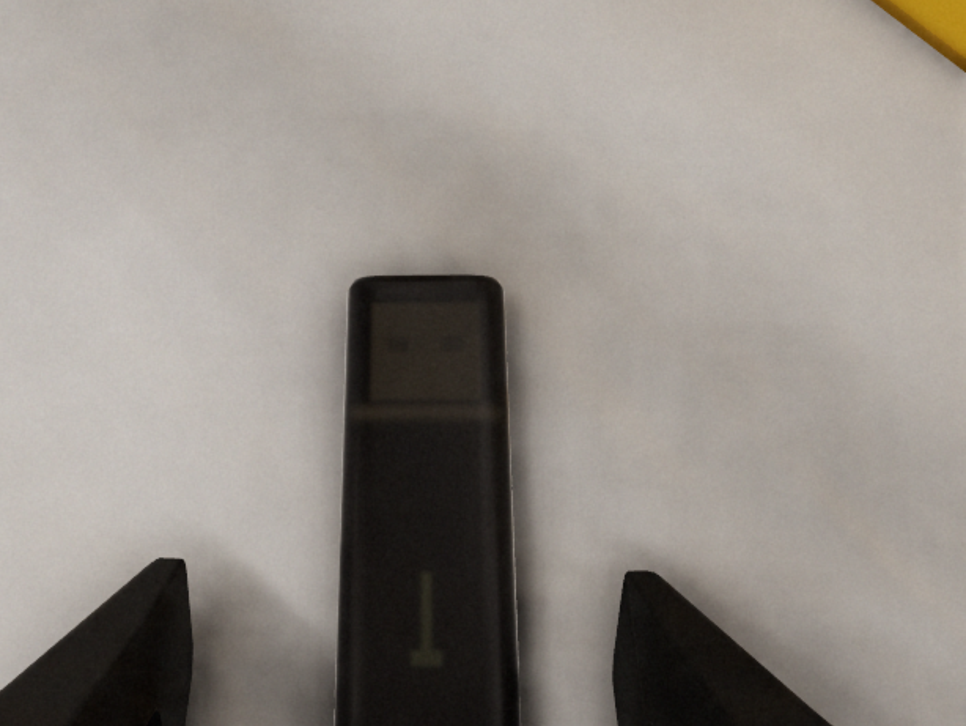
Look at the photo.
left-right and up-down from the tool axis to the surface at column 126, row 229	Left by 35 mm / up by 24 mm.
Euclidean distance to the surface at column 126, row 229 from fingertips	59 mm.
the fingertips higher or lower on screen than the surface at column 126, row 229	Lower.
